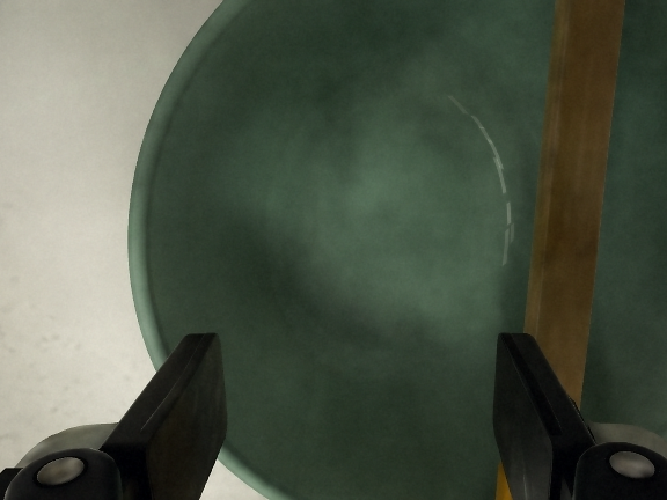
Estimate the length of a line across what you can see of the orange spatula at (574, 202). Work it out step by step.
Physical span ≈ 1.6 cm
Opposite edges: (536, 198), (602, 205)
Apparent span = √((602 - 536)² + (205 - 198)²) = 66 px
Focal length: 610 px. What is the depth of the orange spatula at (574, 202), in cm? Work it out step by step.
Distance = focal length · physical span / apparent span = 610 · 1.6 / 66 = 14.8 cm
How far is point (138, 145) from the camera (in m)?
0.21
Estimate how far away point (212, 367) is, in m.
0.11
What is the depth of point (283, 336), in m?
0.20
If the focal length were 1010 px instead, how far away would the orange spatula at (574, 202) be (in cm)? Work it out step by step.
Distance = focal length · physical span / apparent span = 1010 · 1.6 / 66 = 24.5 cm
